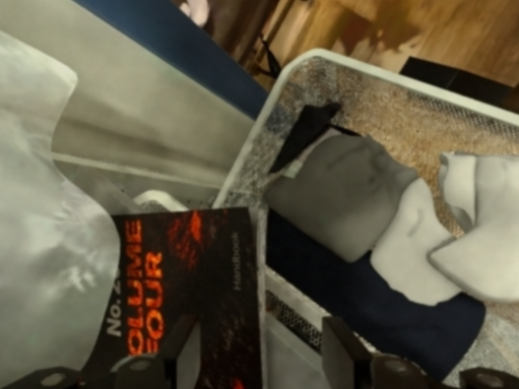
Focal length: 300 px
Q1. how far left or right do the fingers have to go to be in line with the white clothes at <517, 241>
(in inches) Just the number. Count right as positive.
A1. +11.8

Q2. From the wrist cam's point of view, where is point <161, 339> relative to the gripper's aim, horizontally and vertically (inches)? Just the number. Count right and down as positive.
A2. -2.6, +1.7

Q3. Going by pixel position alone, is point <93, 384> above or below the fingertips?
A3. below

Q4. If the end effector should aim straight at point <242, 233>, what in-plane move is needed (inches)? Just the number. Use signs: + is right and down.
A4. -0.3, -1.5

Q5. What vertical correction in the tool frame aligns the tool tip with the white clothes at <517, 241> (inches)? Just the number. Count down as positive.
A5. -0.6

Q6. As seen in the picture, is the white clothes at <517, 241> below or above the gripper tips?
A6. above

